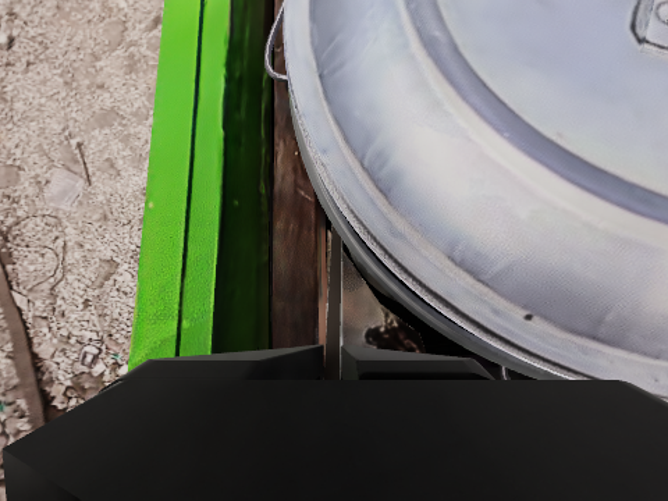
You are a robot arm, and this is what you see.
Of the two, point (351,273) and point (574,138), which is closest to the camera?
point (574,138)
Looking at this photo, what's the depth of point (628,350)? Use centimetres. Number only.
7.3
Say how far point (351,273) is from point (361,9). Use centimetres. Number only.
13.3
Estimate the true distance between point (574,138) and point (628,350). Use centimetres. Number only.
6.2
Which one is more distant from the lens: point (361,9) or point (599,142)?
point (361,9)
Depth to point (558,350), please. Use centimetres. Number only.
7.4
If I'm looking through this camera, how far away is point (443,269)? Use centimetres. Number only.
8.2
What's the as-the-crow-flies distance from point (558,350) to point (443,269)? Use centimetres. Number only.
3.9
